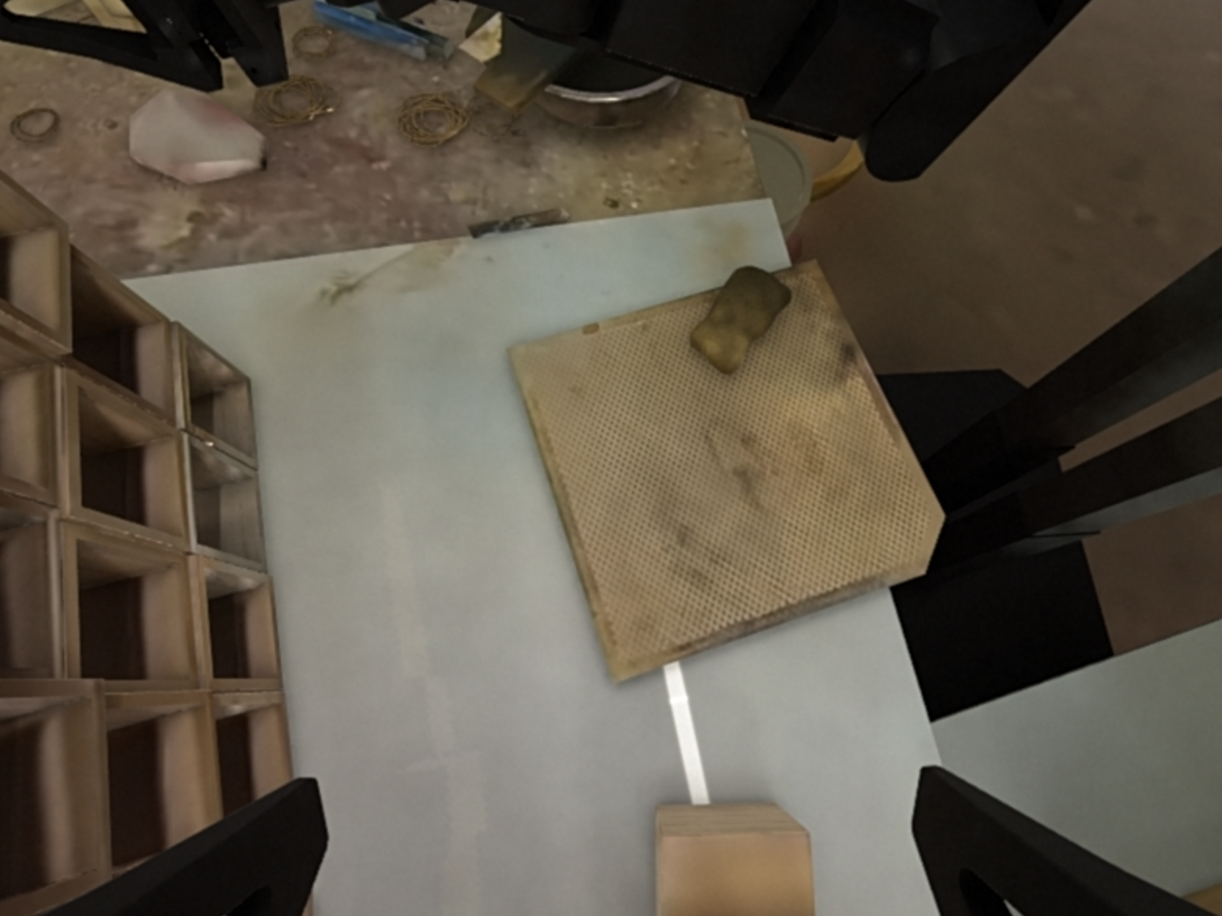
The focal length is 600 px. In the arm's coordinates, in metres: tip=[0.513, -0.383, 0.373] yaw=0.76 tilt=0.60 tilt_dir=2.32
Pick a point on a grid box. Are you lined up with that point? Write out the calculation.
Grid box: pixel (30, 838)
Spot straight below the gripper: (630, 705)
Error right in the picture ≈ -0.251 m
Error up in the picture ≈ -0.042 m
Picture right, in the arm's axes = (cos(yaw), sin(yaw)) = (cos(0.76), sin(0.76)) = (0.725, 0.689)
Picture up, in the arm's axes = (-sin(yaw), cos(yaw)) = (-0.689, 0.725)
Move = error right · picture right + error up · picture up = -0.251 · (0.725, 0.689) + (-0.042) · (-0.689, 0.725) = (-0.153, -0.203) m
Target = tip + move = (0.513, -0.383) + (-0.153, -0.203) = (0.360, -0.586) m
Length of the move = √((-0.153)² + (-0.203)²) = 0.254 m
Lined up (within 0.02 m)? 0.254 ≥ 0.02, so no
